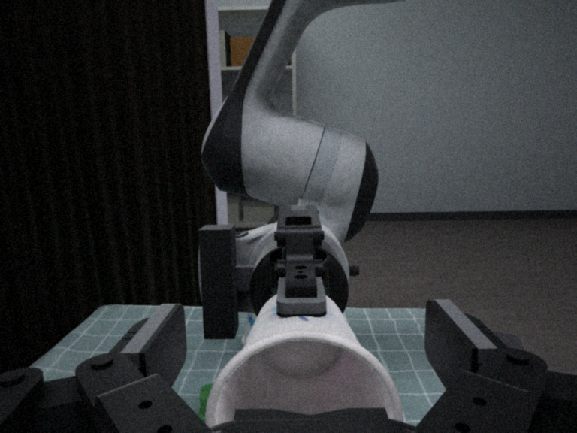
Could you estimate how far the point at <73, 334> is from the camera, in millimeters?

Approximately 650 millimeters.

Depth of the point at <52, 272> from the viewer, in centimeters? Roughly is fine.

83 centimeters or so.

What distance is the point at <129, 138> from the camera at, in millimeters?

The point at <129, 138> sits about 876 millimeters away.

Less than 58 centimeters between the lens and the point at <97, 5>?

no

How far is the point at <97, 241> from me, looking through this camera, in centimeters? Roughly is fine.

The point at <97, 241> sits about 88 centimeters away.

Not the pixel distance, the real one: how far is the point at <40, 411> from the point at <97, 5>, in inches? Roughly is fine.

35 inches or so.

